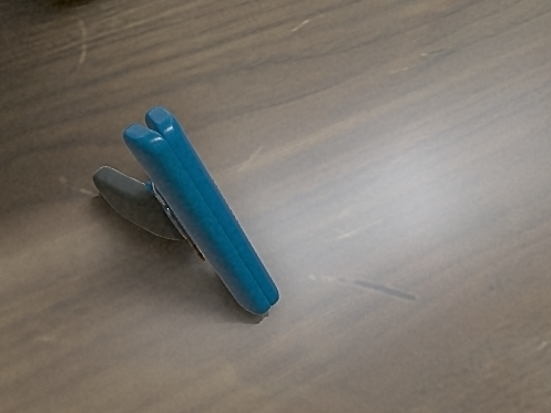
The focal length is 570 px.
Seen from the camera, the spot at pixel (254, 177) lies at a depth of 0.207 metres.
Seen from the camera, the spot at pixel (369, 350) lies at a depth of 0.190 metres.
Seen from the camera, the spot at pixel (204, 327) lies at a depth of 0.189 metres.
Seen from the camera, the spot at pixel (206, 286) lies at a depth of 0.193 metres.
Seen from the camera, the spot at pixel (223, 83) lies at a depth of 0.218 metres.
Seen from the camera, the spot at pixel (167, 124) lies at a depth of 0.134 metres.
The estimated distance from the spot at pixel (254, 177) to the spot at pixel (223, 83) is 0.040 metres.
